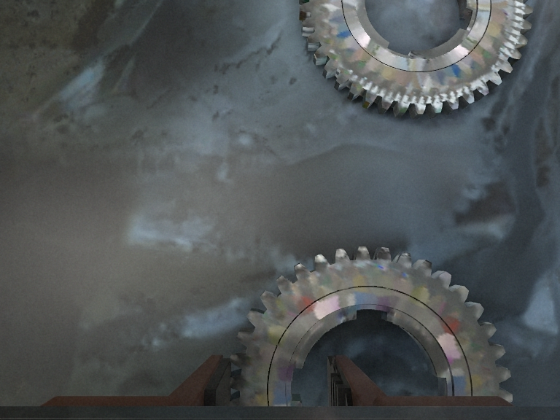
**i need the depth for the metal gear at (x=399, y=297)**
Roughly 14.0 cm.

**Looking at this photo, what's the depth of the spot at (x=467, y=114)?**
Maybe 19.1 cm.

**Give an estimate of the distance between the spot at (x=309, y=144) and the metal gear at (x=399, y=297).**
Around 8.2 cm.

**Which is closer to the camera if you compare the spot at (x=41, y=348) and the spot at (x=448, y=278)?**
Should be the spot at (x=448, y=278).

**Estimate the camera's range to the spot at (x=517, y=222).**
Its depth is about 18.6 cm.

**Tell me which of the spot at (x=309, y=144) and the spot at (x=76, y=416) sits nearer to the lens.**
Closer: the spot at (x=76, y=416)

